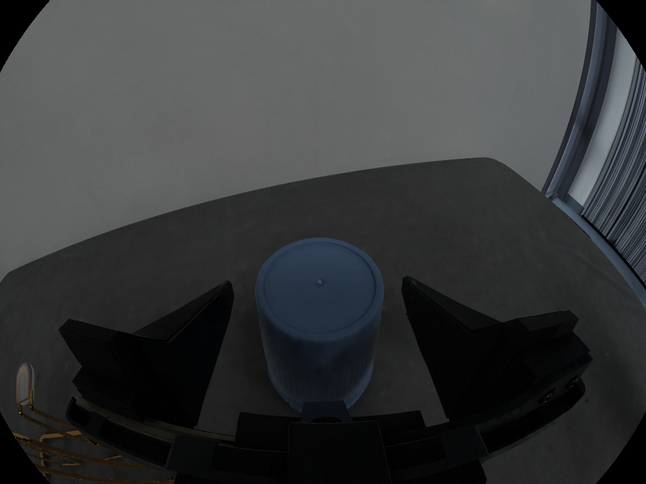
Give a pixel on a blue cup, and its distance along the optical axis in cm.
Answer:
(313, 276), 11.1 cm

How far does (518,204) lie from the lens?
416 millimetres

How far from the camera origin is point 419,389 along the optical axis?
197mm

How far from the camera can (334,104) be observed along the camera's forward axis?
0.38 m

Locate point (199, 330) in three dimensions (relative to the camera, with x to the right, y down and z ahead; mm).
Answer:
(-49, 35, 87)

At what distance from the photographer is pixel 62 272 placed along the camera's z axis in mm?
281

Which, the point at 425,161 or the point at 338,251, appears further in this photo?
the point at 425,161

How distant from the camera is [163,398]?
2.45 inches

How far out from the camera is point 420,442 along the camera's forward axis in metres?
0.03

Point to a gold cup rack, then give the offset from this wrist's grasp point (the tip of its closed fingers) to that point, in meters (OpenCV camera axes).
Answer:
[170, 481], offset (-0.113, 0.157, -0.027)

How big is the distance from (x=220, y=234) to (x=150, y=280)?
12.3 centimetres

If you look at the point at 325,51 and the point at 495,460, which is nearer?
the point at 495,460

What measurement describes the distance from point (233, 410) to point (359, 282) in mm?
182

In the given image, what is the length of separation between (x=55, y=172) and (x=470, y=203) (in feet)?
2.47

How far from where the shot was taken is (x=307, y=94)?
0.35 metres

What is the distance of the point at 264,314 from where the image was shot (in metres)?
0.10

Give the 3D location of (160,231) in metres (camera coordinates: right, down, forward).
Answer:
(-0.266, -0.017, 0.353)

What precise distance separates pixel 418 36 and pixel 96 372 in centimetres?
54.9

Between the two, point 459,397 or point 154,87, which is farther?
point 154,87
